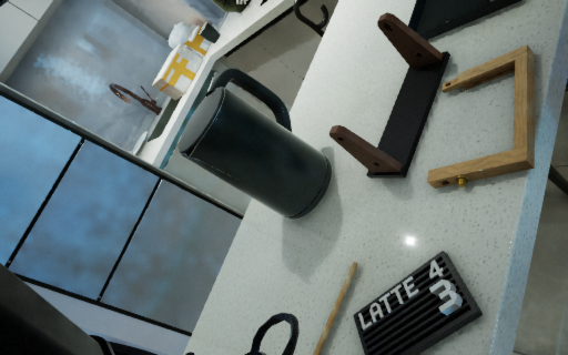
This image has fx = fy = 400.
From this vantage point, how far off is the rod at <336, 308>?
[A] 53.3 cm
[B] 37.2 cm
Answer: [A]
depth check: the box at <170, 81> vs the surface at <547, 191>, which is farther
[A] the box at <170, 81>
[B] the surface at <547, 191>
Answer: [A]
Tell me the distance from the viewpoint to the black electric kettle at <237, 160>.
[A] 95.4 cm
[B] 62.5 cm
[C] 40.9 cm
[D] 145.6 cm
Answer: [B]
